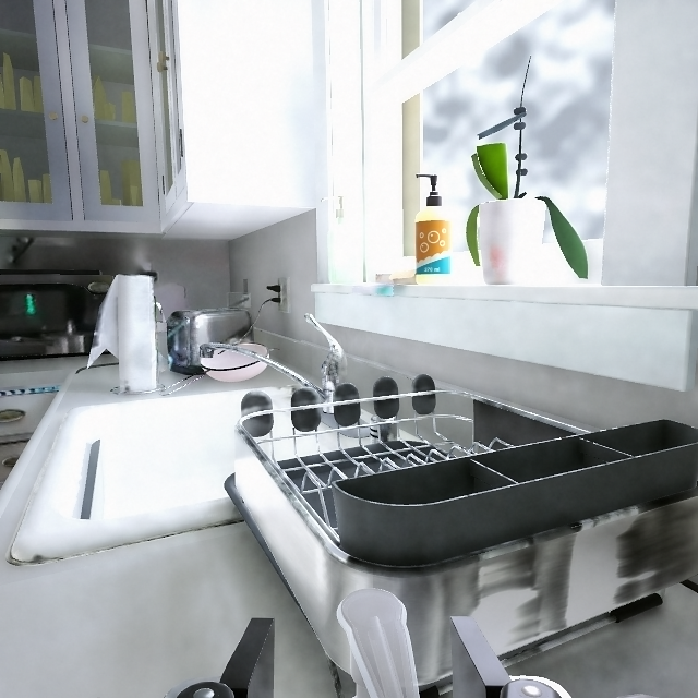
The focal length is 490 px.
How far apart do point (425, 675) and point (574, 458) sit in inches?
7.34

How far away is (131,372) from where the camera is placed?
47.10 inches

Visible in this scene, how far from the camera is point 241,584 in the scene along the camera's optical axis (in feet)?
1.455

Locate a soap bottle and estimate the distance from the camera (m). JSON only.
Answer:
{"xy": [432, 228], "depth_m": 0.801}

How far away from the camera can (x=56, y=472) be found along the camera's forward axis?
661 millimetres

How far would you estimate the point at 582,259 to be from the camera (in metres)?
0.605

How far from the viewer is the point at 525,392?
2.168ft

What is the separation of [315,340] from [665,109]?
1021 millimetres

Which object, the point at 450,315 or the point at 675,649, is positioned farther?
the point at 450,315

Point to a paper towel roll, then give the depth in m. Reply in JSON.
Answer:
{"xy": [137, 352], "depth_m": 1.197}

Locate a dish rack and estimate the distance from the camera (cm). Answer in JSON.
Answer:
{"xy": [329, 516], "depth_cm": 52.6}

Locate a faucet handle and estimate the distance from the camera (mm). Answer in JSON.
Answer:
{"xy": [336, 362], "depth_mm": 909}

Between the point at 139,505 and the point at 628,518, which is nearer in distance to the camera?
the point at 628,518

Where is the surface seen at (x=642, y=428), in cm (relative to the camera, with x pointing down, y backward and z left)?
(6.3, -39.4, -23.6)

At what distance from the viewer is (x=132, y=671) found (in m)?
0.345

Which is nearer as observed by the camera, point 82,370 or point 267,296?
point 82,370

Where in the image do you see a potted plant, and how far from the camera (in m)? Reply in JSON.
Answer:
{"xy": [509, 248], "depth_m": 0.644}

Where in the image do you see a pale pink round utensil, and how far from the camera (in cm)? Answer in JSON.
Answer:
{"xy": [239, 369], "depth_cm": 130.8}

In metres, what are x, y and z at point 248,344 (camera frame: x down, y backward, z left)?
(-0.015, -1.474, 0.303)

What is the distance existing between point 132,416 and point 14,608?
0.647m

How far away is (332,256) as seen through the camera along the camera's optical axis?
110.6 centimetres

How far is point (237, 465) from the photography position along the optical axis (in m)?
0.511

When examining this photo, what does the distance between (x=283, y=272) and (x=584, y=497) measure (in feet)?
4.597
